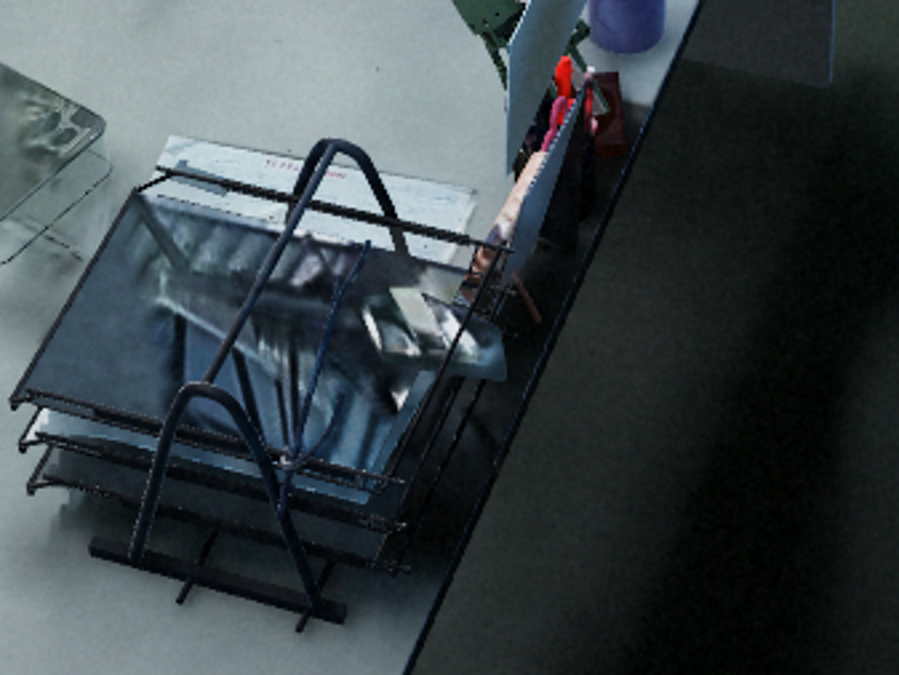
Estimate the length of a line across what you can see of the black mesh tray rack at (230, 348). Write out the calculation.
Real size: about 39.0 cm
Opposite edges: (157, 573), (385, 187)
Apparent size = sqrt((385 - 157)^2 + (573 - 187)^2) = 448 px
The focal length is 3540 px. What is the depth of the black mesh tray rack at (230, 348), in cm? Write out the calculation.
Distance = focal length * real size / apparent size = 3540 * 39.0 / 448 = 308.2 cm
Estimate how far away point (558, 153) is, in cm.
321.4
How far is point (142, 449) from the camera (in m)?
3.10
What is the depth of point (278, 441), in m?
2.97
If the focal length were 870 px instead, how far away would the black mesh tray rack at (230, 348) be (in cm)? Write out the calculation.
Distance = focal length * real size / apparent size = 870 * 39.0 / 448 = 75.7 cm
